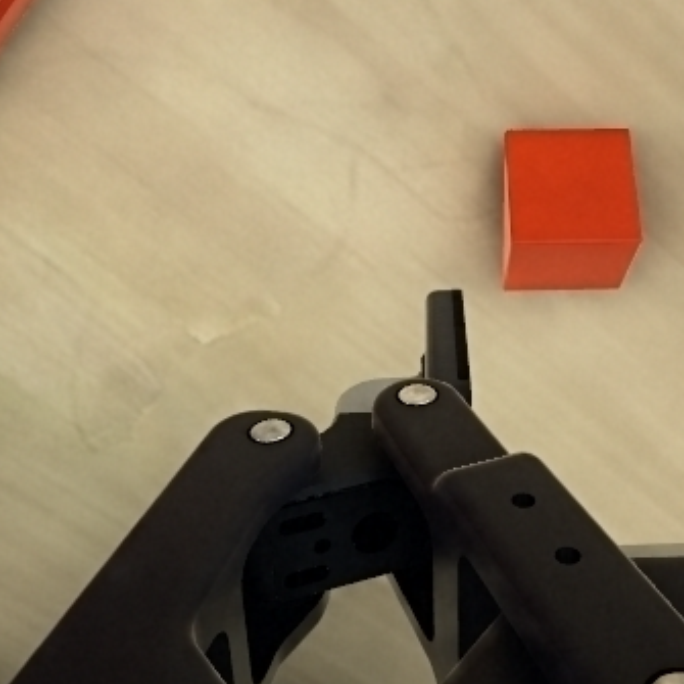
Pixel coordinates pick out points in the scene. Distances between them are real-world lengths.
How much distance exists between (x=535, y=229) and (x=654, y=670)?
13.8 cm

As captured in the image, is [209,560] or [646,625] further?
[209,560]

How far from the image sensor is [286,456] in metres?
0.112

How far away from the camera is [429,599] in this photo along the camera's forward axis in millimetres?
121

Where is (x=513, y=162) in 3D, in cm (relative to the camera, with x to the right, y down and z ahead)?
(3.9, -4.1, 20.5)

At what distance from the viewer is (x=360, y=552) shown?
121mm

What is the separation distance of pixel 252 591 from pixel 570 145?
12.9cm

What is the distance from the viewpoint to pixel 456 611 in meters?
0.101

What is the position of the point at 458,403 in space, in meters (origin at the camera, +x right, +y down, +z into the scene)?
(0.015, 0.008, 0.118)

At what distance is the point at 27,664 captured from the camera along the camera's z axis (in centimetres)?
8.7

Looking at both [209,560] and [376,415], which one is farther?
[376,415]

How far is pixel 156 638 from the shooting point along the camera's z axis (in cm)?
8.8

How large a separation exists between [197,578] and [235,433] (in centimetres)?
2.5

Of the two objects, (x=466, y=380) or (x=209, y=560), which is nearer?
(x=209, y=560)

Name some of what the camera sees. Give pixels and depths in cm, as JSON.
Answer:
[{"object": "small red triangle block", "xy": [572, 201], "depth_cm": 20.1}]

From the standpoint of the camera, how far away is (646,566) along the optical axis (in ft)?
0.305

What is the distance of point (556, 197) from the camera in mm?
202
